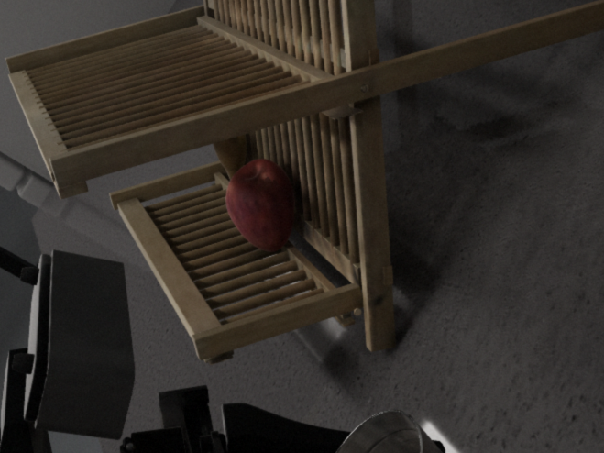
Q1. Depth ordering question: the apple at [271, 193] in front of the surface at [576, 243] relative to the camera? Reply YES or NO.
A1. NO

Q2. Depth ordering question: the surface at [21, 437] in front of the surface at [458, 406] relative to the camera? Reply YES or NO.
A2. YES

Q3. Depth ordering question: the surface at [211, 425] in front of the dish rack at [97, 92] relative to the camera? Reply YES or NO.
A3. YES

Q4. Check whether the distance from the camera to the surface at [341, 167] exceeds 2000 millimeters. Reply YES or NO.
A4. NO

Q5. How far does the camera sit from the surface at [499, 56] (mm)? Reply in plain English.
A5. Approximately 743 millimeters.

